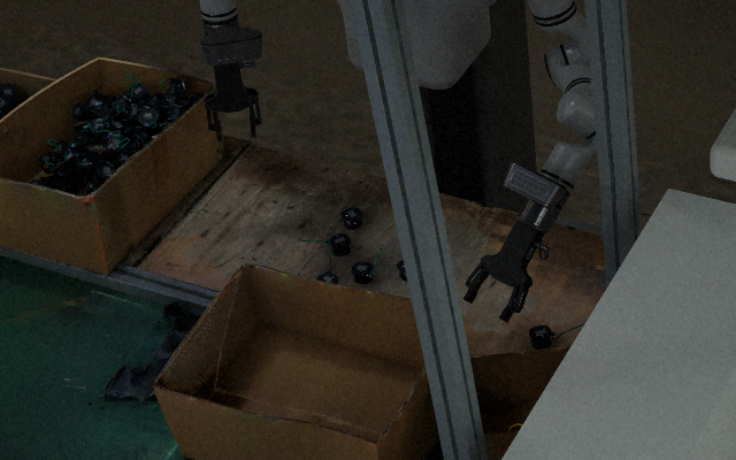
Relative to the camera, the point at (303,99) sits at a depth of 16.9 ft.
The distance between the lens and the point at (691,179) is 15.6 ft.
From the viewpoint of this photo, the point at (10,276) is 11.7 ft away.
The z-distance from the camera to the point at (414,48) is 11.3 ft.
